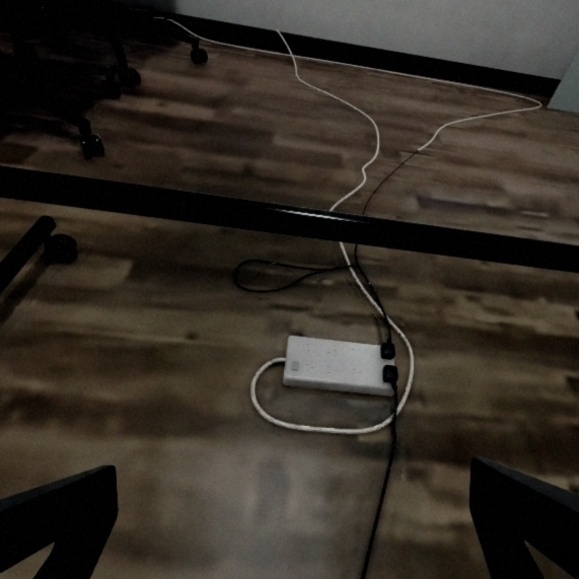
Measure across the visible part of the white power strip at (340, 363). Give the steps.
True span ≈ 9.1 cm
Endpoints: (338, 390), (343, 341)
Span in the image = sqrt((343 - 338)^2 + (390 - 341)^2) = 49 px
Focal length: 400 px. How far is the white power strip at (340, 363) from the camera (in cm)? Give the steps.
Distance from the camera = focal length * true span / span in the image = 400 * 9.1 / 49 = 74.3 cm
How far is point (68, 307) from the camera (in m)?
0.753
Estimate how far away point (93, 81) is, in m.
1.443
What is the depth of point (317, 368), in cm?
70.9
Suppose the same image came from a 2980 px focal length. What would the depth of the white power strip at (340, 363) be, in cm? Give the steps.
Distance from the camera = focal length * true span / span in the image = 2980 * 9.1 / 49 = 553.4 cm
